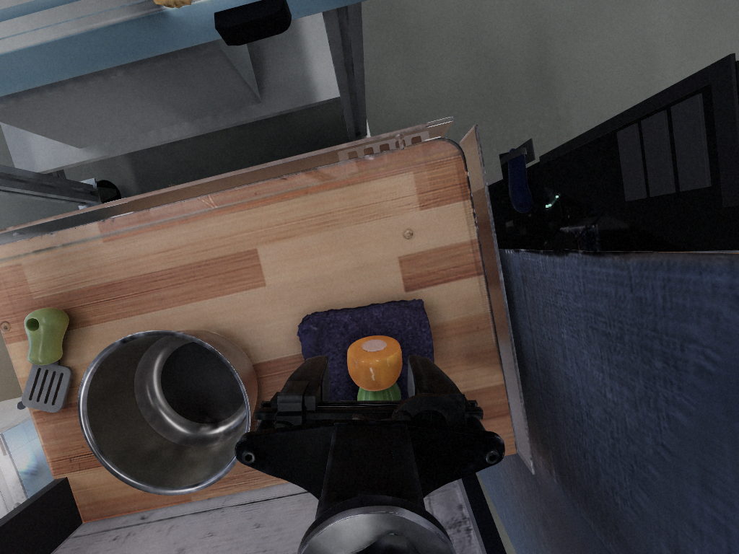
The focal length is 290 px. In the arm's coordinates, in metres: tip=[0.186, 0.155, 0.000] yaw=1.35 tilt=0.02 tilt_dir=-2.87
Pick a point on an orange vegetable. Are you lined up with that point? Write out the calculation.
Orange vegetable: at (379, 377)
Where the gripper would land: (369, 367)
Gap right in the picture ~ 0.006 m
Gap up in the picture ~ -0.007 m
Picture right, in the arm's axes = (cos(yaw), sin(yaw)) = (cos(1.35), sin(1.35)) = (0.219, 0.976)
Picture up, in the arm's axes = (-sin(yaw), cos(yaw)) = (-0.976, 0.219)
Move = gap right * picture right + gap up * picture up = 0.006 * (0.219, 0.976) + (-0.007) * (-0.976, 0.219) = (0.008, 0.004) m
New position = tip + move = (0.186, 0.155) + (0.008, 0.004) = (0.194, 0.159) m
Distance to move = sqrt(0.008**2 + 0.004**2) = 0.009 m
Lined up (within 0.02 m)? 0.009 < 0.02, so yes
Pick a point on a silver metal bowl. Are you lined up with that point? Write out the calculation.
Silver metal bowl: at (170, 402)
Where the gripper would land: (369, 367)
Gap right in the picture ~ -0.165 m
Gap up in the picture ~ -0.053 m
Picture right, in the arm's axes = (cos(yaw), sin(yaw)) = (cos(1.35), sin(1.35)) = (0.219, 0.976)
Picture up, in the arm's axes = (-sin(yaw), cos(yaw)) = (-0.976, 0.219)
Move = gap right * picture right + gap up * picture up = -0.165 * (0.219, 0.976) + (-0.053) * (-0.976, 0.219) = (0.016, -0.173) m
New position = tip + move = (0.186, 0.155) + (0.016, -0.173) = (0.202, -0.018) m
Distance to move = sqrt(0.016**2 + (-0.173)**2) = 0.174 m
Lined up (within 0.02 m)? 0.174 >= 0.02, so no
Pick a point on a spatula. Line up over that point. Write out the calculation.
Spatula: at (44, 324)
Where the gripper would land: (369, 367)
Gap right in the picture ~ -0.243 m
Gap up in the picture ~ 0.016 m
Picture right, in the arm's axes = (cos(yaw), sin(yaw)) = (cos(1.35), sin(1.35)) = (0.219, 0.976)
Picture up, in the arm's axes = (-sin(yaw), cos(yaw)) = (-0.976, 0.219)
Move = gap right * picture right + gap up * picture up = -0.243 * (0.219, 0.976) + 0.016 * (-0.976, 0.219) = (-0.069, -0.234) m
New position = tip + move = (0.186, 0.155) + (-0.069, -0.234) = (0.117, -0.079) m
Distance to move = sqrt((-0.069)**2 + (-0.234)**2) = 0.244 m
Lined up before moving (within 0.02 m)? 0.244 >= 0.02, so no
